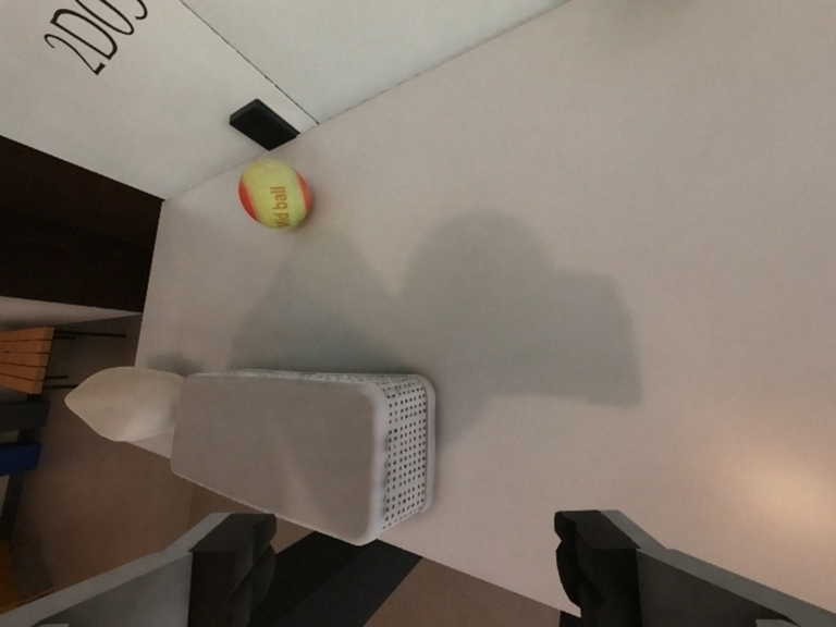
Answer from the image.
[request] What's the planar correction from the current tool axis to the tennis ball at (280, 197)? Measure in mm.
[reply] Go 129 mm to the left and 187 mm up.
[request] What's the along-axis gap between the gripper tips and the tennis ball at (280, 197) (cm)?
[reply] 18.5 cm along the approach axis.
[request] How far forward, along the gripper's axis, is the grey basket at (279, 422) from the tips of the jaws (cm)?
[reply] Approx. 13.6 cm.
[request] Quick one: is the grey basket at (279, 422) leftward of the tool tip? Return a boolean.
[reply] True
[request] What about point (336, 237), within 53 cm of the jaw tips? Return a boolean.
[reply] True
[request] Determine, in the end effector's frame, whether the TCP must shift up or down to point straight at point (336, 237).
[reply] For pointing at point (336, 237), the required vertical shift in the end effector's frame is up.
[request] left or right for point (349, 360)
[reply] Point (349, 360)? left.
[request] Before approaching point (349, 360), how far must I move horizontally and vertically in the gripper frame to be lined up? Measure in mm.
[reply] To center point (349, 360) on the tool axis, the gripper moves 61 mm to the left and 37 mm up.
